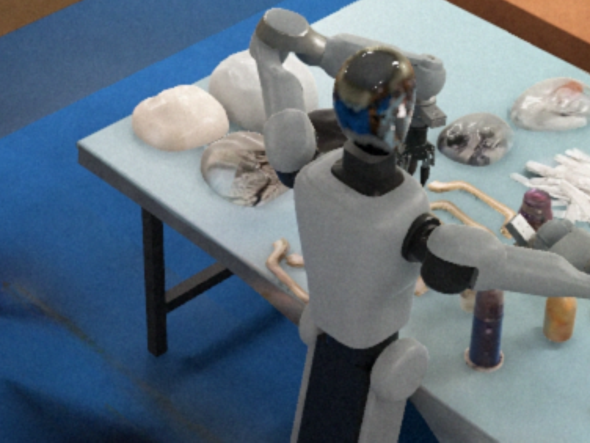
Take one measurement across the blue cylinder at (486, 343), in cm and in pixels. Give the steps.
Actual span ~ 6.8 cm
Opposite edges: (469, 343), (500, 343)
Span in pixels = 500 - 469 = 31 px
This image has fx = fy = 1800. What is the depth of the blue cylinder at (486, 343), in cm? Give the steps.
Depth = focal length * actual span / span in pixels = 1800 * 6.8 / 31 = 394.8 cm
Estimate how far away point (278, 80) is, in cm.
383.9
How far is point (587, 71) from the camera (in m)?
5.19
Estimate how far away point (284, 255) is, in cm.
431.6
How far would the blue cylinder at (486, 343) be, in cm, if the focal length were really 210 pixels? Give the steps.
Depth = focal length * actual span / span in pixels = 210 * 6.8 / 31 = 46.1 cm
